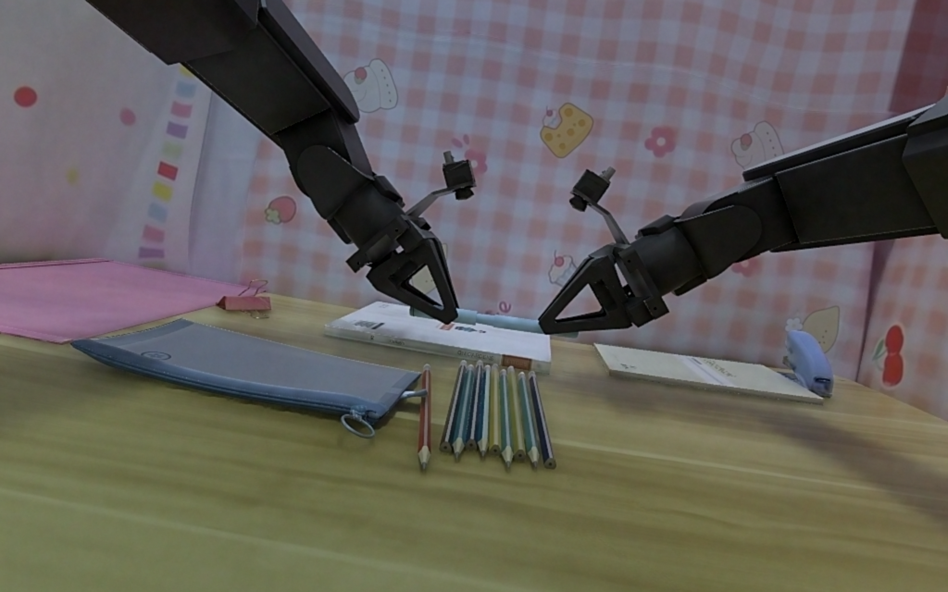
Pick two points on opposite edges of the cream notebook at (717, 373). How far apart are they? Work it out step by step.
Real span ~ 21.6 cm
Edge pixels: (599, 357), (800, 385)
Span in pixels = sqrt((800 - 599)**2 + (385 - 357)**2) = 203 px
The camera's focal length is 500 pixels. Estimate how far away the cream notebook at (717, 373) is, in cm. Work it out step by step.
Distance = focal length * real span / span in pixels = 500 * 21.6 / 203 = 53.2 cm
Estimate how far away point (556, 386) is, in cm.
45.9
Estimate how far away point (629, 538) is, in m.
0.230
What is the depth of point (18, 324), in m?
0.388
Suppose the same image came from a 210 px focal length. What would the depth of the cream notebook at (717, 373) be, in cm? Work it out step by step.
Distance = focal length * real span / span in pixels = 210 * 21.6 / 203 = 22.3 cm
